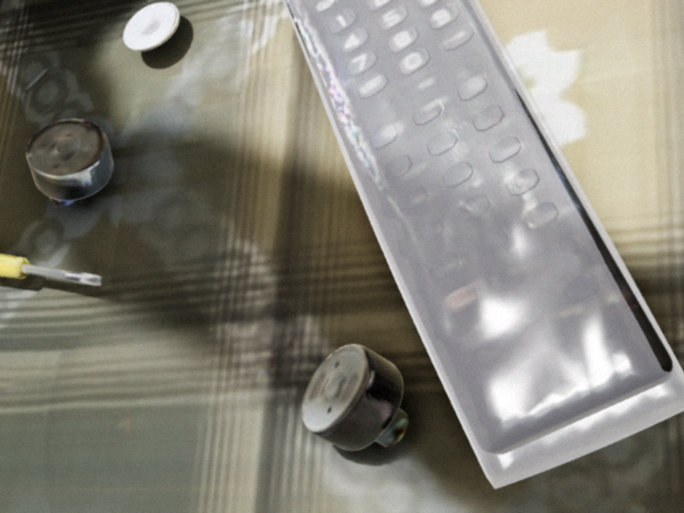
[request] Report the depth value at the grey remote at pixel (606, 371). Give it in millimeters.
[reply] 246
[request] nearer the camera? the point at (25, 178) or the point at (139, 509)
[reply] point at (139, 509)
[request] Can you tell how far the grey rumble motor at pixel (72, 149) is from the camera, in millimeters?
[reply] 344
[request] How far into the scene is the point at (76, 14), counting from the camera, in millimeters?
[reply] 394
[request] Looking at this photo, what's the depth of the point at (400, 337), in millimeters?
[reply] 292
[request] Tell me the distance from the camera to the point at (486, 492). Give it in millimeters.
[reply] 266
